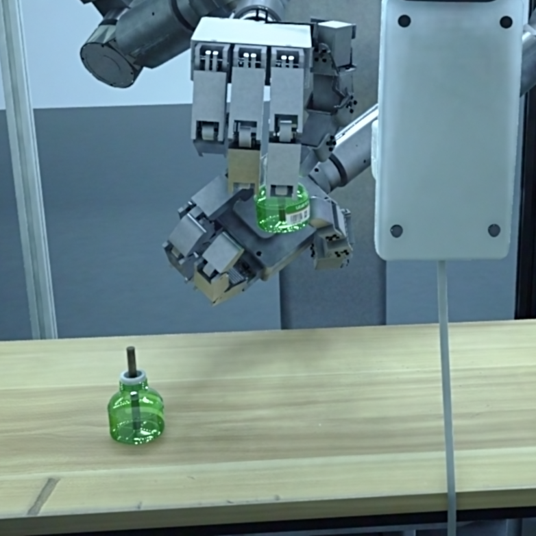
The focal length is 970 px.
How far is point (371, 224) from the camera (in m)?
1.225
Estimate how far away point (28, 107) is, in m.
1.804
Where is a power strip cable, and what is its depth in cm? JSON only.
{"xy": [447, 421], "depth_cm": 70.0}
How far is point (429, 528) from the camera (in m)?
1.125
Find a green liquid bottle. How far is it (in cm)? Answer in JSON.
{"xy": [138, 421], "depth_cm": 78.0}
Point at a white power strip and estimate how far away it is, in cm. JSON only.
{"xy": [433, 57], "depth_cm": 61.8}
